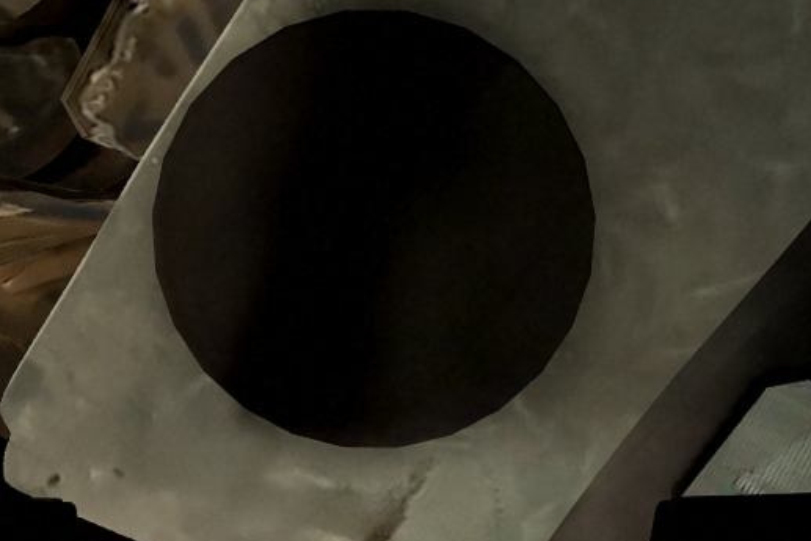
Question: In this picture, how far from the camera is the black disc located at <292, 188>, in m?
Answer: About 0.093 meters.

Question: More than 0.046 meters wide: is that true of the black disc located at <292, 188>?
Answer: Yes.

